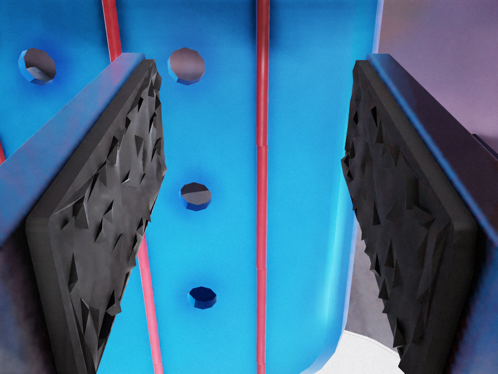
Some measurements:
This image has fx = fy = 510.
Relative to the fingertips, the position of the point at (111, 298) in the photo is lower.
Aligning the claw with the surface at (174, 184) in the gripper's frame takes 2.6 cm left and 4.3 cm down.
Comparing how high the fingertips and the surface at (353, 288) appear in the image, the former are higher.
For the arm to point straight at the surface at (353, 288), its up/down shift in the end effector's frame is 30.2 cm down.
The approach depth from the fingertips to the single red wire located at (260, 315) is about 4.9 cm.
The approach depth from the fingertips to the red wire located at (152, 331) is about 4.9 cm.
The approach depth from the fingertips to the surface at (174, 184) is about 5.2 cm.
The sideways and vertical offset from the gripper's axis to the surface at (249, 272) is 0.2 cm left and 7.8 cm down.
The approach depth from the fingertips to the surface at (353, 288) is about 30.6 cm.
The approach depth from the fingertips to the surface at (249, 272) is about 5.2 cm.
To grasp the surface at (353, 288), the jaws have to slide right.
